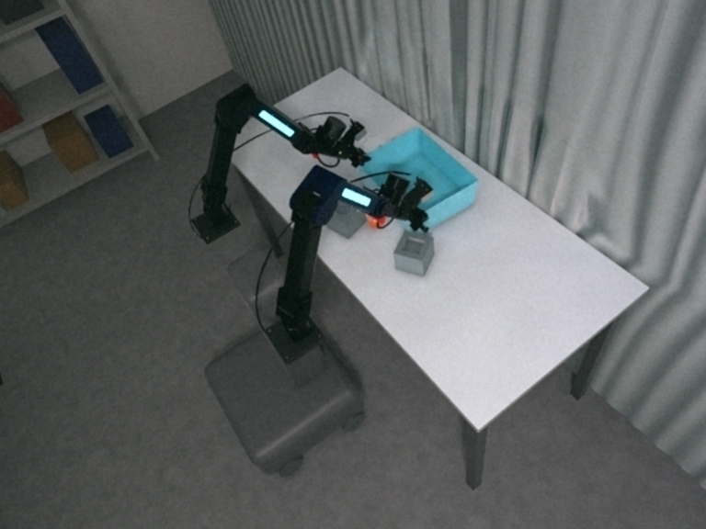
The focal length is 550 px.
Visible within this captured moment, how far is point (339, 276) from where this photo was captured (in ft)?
5.38

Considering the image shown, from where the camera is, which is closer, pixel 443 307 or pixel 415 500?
pixel 443 307

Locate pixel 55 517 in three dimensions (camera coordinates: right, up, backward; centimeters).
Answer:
(-114.3, -97.3, -210.2)

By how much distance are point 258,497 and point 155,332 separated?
36.80 inches

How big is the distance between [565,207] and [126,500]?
6.240 feet

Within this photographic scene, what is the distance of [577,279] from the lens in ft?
4.95

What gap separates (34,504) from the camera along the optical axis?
84.45 inches

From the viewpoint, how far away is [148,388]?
2.37 m

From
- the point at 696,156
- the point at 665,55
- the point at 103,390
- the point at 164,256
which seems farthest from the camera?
the point at 164,256

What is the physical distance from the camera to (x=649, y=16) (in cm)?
103.9

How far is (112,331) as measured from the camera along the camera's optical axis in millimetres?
2579

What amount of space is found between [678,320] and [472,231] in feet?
1.96

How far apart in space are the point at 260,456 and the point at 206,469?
382 millimetres

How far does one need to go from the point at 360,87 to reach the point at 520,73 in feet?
2.86

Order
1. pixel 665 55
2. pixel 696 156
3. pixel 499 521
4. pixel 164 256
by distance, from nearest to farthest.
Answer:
pixel 665 55, pixel 696 156, pixel 499 521, pixel 164 256

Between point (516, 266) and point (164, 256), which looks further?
point (164, 256)

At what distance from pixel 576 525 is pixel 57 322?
2410 mm

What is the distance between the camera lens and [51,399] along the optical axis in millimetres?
2414

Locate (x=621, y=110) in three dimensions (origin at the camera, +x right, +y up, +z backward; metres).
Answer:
(0.598, 0.343, -1.217)

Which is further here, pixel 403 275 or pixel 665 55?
pixel 403 275

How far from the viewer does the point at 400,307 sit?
5.071 ft

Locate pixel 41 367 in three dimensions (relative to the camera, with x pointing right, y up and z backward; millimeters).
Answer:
(-1434, -476, -2520)

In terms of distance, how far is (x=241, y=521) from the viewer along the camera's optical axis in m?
1.99
